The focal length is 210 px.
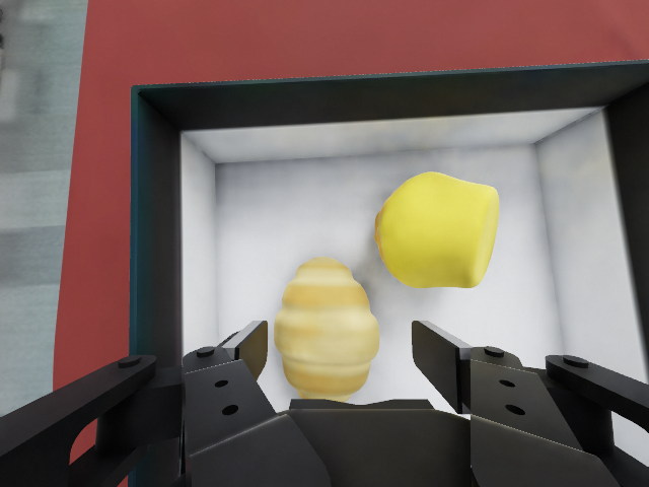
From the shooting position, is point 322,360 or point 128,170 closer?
point 322,360

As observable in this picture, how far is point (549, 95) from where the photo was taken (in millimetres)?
112

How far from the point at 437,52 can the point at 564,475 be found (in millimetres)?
244

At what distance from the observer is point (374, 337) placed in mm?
119

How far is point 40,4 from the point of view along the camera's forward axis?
3.285 ft

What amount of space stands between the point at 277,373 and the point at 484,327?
0.495 feet

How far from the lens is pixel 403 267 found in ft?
0.36

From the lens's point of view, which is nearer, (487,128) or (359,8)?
(487,128)

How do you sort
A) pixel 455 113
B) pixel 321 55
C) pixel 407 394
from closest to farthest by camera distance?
pixel 455 113 → pixel 407 394 → pixel 321 55

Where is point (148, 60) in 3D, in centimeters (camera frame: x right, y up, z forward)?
(-14.1, 14.7, 17.1)

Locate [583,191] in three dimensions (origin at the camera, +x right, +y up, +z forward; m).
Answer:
(0.165, 0.033, 0.136)

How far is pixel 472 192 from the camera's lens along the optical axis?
0.10m

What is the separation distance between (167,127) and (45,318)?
1.38m

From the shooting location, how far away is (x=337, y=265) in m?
0.14

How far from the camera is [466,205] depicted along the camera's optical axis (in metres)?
0.09

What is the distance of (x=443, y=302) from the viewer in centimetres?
15.5

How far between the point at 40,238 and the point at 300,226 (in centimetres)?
141.5
